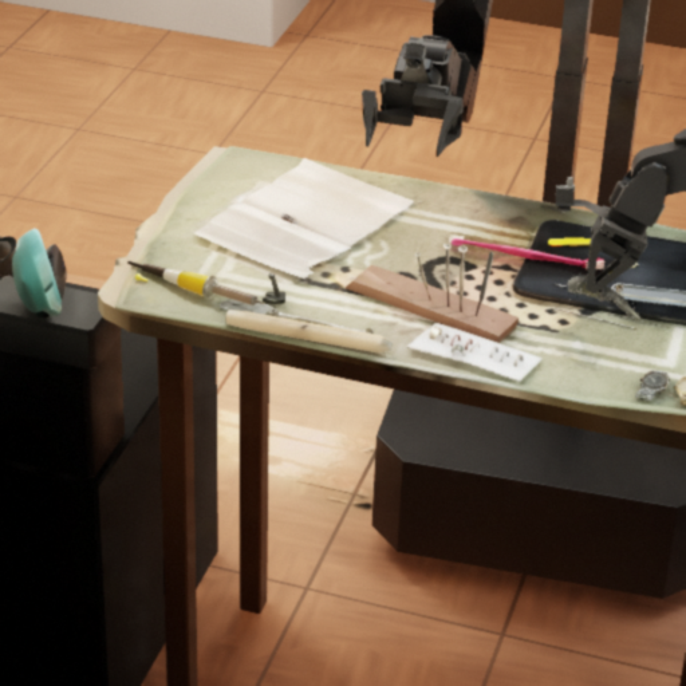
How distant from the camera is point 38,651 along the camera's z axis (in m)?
3.18

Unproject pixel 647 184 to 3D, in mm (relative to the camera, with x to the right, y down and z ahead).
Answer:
(402, -210, 2601)

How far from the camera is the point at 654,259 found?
2.89 meters

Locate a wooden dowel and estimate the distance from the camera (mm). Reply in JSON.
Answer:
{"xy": [316, 331], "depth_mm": 2664}

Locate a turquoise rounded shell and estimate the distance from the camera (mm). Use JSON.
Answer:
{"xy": [26, 261], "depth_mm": 2772}

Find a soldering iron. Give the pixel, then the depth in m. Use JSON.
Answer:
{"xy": [201, 286], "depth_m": 2.747}

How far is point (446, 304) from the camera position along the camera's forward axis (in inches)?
108.30

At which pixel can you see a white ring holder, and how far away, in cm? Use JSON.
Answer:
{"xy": [444, 351], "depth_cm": 265.4}

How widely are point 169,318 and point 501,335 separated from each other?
45.8cm

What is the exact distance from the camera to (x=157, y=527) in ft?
10.70

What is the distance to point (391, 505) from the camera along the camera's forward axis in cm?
355.1

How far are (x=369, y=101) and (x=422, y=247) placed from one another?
232 mm

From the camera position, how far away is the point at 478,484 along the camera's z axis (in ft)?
11.34

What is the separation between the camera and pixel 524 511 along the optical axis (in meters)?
3.46

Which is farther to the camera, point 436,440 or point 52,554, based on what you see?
point 436,440

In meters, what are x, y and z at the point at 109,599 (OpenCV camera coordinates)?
(-0.368, 0.403, 3.097)

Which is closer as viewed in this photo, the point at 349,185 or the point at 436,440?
the point at 349,185

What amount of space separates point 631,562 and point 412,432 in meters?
0.45

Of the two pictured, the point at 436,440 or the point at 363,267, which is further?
the point at 436,440

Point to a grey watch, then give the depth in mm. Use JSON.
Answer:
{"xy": [650, 382], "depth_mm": 2609}

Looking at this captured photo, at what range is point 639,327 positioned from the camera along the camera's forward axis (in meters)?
2.75

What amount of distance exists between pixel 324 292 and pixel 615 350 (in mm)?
418

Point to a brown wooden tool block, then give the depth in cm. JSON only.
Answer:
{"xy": [484, 322], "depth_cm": 271.8}
